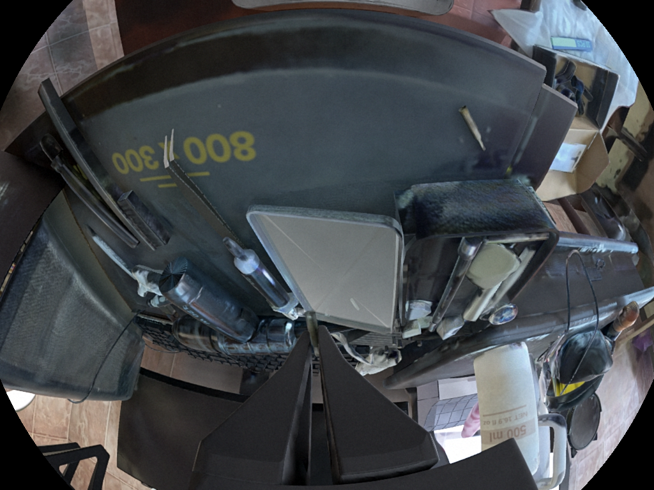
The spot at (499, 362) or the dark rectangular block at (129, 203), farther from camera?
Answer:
The spot at (499, 362)
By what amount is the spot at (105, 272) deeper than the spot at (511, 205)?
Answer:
14.0 cm
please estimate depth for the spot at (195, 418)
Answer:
33.8 cm
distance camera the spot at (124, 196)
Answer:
13.0 cm
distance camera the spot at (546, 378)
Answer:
25.2 cm
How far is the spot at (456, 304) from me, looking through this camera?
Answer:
17.0 cm
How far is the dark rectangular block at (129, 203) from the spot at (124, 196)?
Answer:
1.0 cm
